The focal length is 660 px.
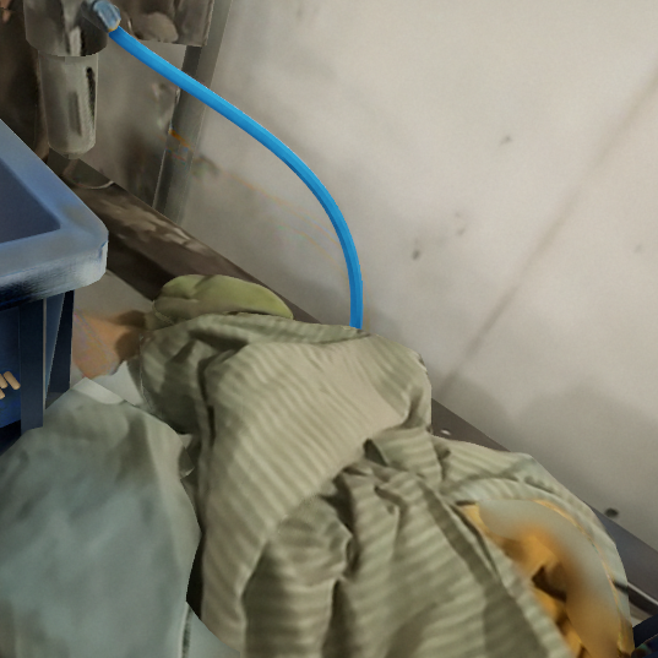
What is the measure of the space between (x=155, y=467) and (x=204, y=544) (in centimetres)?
4.8

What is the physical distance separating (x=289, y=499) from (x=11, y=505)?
132 mm

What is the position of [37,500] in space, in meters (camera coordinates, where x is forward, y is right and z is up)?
(0.307, -0.135, -0.080)

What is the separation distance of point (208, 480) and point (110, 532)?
4.9cm

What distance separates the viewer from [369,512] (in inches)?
12.91

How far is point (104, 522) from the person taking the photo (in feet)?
0.972

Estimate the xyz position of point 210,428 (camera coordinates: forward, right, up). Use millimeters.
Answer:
(348, -62, -52)

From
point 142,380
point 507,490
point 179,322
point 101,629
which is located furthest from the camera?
point 179,322

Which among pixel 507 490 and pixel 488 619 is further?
pixel 507 490

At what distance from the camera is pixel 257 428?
0.314 meters

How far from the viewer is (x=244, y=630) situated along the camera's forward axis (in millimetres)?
273

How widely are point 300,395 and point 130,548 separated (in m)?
0.107

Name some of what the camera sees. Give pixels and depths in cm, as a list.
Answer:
- blue air hose (156, 61): 38.4 cm

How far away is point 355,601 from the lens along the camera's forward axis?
0.979ft

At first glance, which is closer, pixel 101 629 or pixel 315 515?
pixel 101 629

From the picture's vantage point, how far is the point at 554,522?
35.0 centimetres

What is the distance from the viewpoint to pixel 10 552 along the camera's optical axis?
0.947 ft

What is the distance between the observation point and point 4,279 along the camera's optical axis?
26.1 cm
